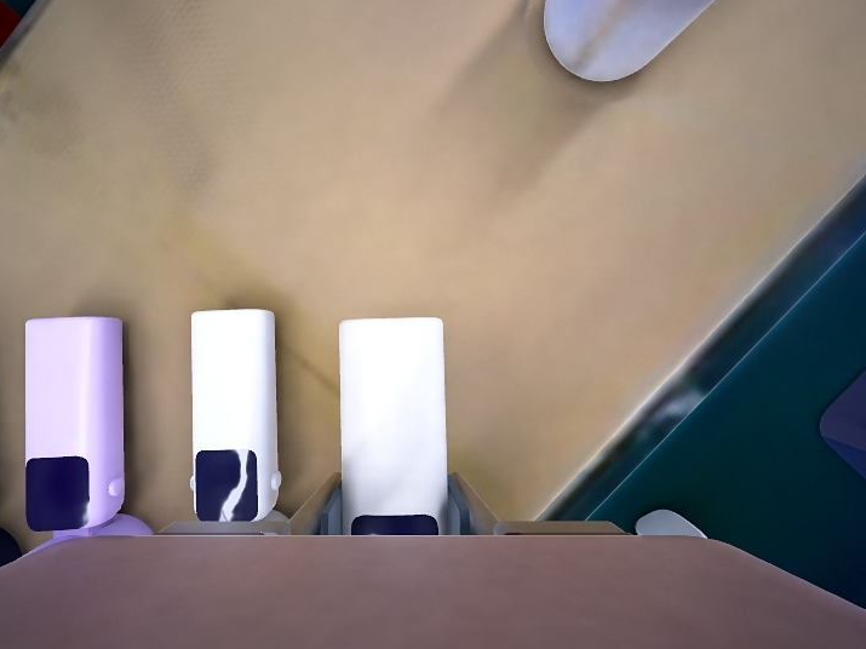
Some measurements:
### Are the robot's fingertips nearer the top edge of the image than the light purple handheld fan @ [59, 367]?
no

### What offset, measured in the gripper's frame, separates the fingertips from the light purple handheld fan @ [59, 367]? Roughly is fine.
left: 16 cm; up: 5 cm; forward: 2 cm

